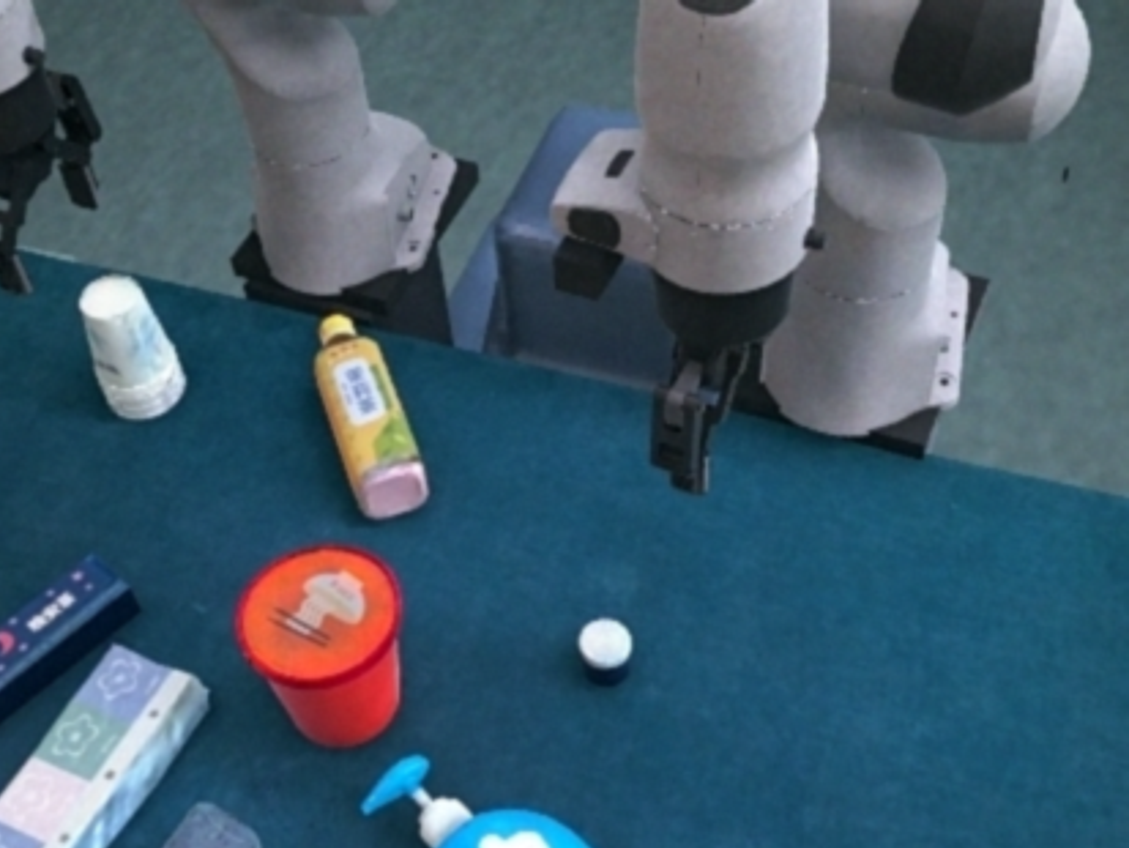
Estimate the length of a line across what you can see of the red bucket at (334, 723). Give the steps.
Physical span ≈ 8.3 cm
Edges: (293, 720), (398, 684)
Apparent span = √((398 − 293)² + (720 − 684)²) = 111 px
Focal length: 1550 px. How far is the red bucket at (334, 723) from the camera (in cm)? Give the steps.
Depth = focal length × physical span / apparent span = 1550 × 8.3 / 111 = 115.9 cm
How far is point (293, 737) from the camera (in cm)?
119.3
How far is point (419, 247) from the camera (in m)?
1.476
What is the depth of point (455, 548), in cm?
128.3
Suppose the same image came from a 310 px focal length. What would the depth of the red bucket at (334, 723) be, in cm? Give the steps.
Depth = focal length × physical span / apparent span = 310 × 8.3 / 111 = 23.2 cm
